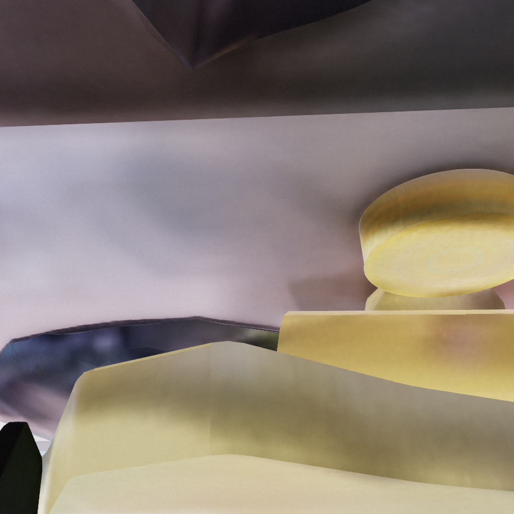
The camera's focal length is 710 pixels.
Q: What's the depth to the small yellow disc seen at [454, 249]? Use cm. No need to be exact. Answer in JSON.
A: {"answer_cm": 21}
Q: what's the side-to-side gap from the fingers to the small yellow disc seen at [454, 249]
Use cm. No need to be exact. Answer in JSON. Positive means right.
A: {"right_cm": 5}
